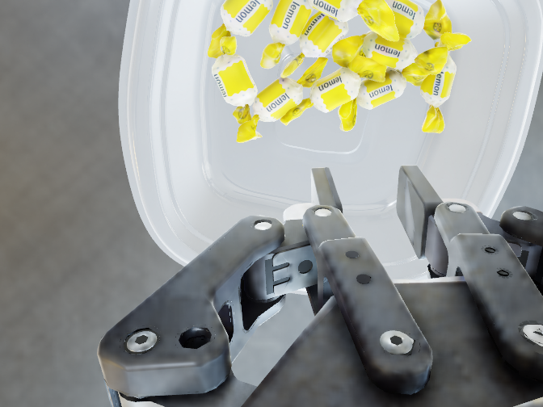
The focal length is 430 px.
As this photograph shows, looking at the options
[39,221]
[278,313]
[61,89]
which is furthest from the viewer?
[278,313]

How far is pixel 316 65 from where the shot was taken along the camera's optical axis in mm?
210

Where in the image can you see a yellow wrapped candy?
[438,87]

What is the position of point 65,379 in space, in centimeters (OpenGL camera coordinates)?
(-14.5, -12.6, -32.4)

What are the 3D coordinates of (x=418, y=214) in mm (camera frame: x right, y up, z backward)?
(50, -4, -140)

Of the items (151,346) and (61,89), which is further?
(61,89)

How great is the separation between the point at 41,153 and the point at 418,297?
0.227m

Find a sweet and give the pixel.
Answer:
(372, 98)

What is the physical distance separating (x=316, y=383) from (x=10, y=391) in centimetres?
33.6

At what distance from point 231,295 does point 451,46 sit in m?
0.167

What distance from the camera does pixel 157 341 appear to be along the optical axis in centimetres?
8.2

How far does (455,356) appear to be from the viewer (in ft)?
0.251

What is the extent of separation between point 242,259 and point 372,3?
0.436ft

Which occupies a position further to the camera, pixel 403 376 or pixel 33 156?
pixel 33 156

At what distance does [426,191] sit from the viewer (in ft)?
0.463

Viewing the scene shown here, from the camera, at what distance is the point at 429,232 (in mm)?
133

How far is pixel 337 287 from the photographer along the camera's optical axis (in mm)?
89

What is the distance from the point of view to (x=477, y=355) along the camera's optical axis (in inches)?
3.01

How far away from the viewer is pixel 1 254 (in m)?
0.278
